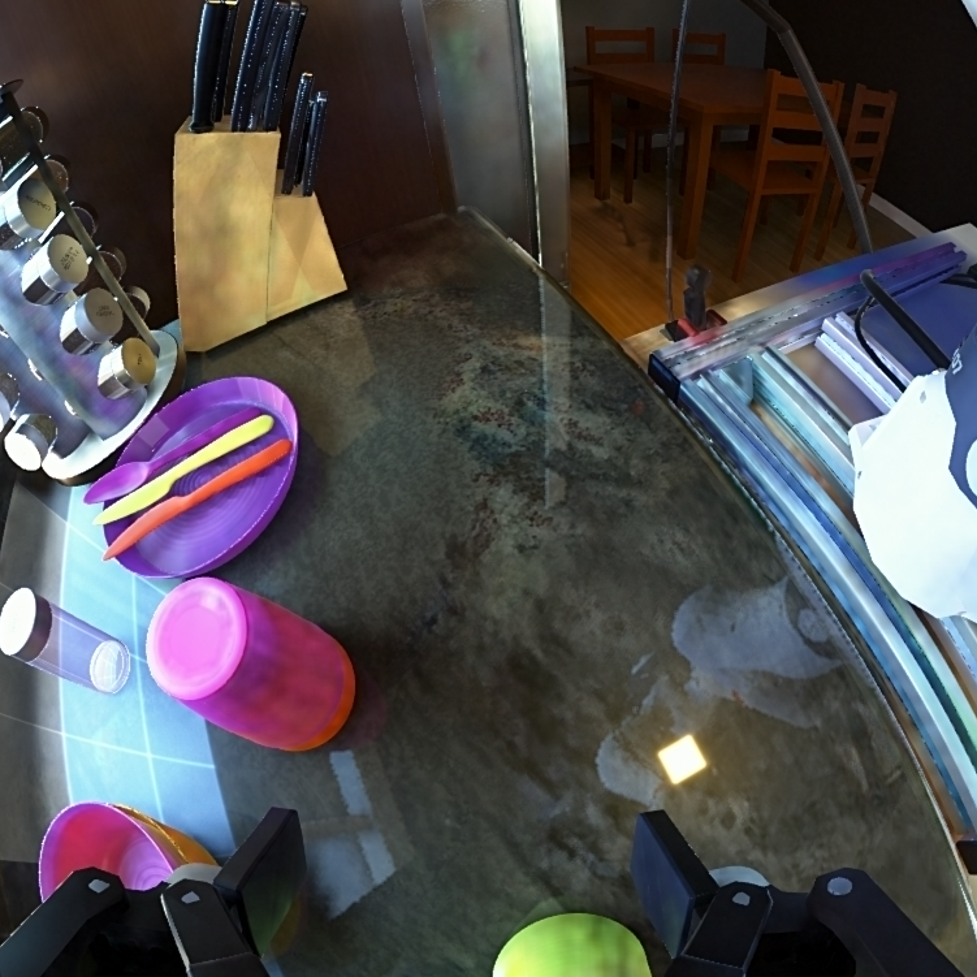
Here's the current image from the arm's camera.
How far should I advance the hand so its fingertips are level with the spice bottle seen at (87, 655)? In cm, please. Close to 12.2 centimetres.
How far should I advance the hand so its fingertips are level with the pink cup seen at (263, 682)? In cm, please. Close to 6.6 centimetres.
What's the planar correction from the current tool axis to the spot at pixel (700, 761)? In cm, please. Aligning the claw with the spot at pixel (700, 761) in the gripper frame takes 11.8 centimetres to the right and 4.0 centimetres down.
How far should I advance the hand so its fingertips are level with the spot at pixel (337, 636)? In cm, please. Close to 16.1 centimetres.
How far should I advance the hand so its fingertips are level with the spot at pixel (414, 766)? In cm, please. Close to 12.0 centimetres.
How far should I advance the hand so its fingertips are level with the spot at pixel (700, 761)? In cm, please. Close to 10.1 centimetres.
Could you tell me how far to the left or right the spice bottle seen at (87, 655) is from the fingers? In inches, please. About 9.5 inches to the left.
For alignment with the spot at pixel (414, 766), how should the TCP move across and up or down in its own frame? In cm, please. It's 3.0 centimetres to the left and 4.2 centimetres down in the gripper's frame.
